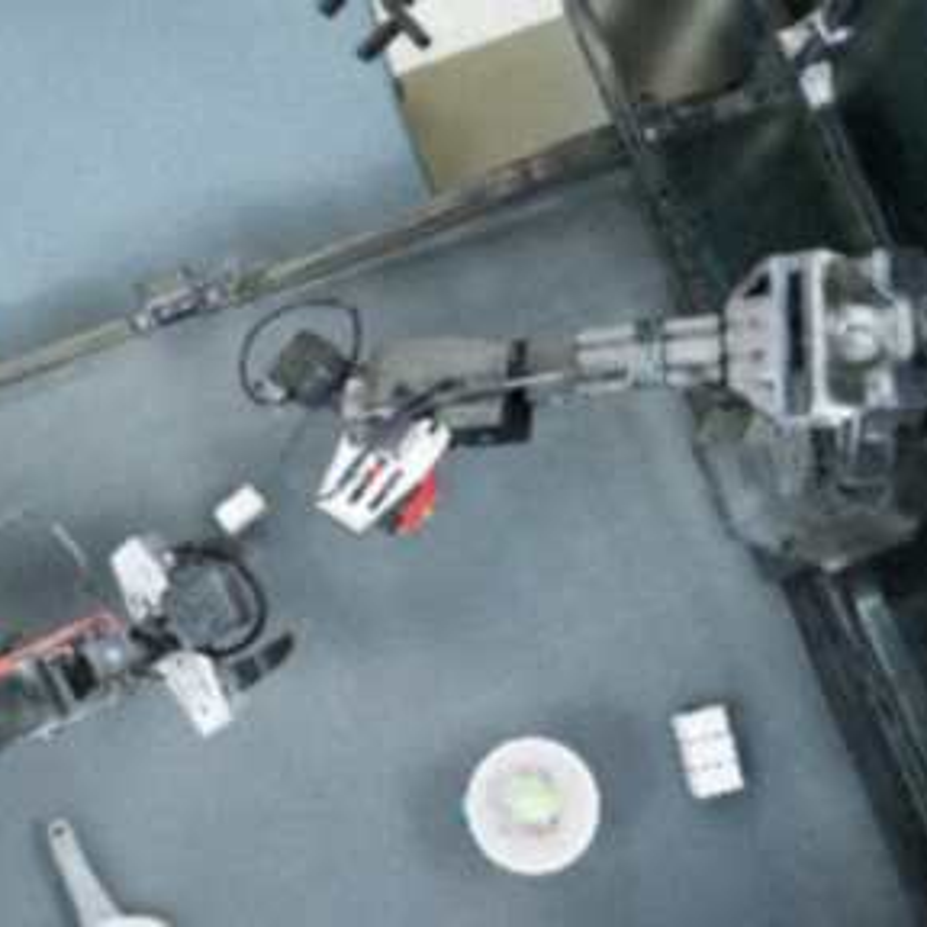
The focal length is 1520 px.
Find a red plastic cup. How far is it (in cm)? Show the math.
Pixel: (526, 754)
Edge pixels: (466, 806), (598, 806)
Span in the image = 598 − 466 = 132 px
Physical span ≈ 10.2 cm
Distance from the camera = focal length × physical span / span in the image = 1520 × 10.2 / 132 = 117.5 cm
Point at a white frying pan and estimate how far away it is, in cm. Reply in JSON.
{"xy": [75, 864], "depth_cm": 120.7}
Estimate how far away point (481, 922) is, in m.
1.255
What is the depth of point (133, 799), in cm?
125.2
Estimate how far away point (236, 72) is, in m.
1.530
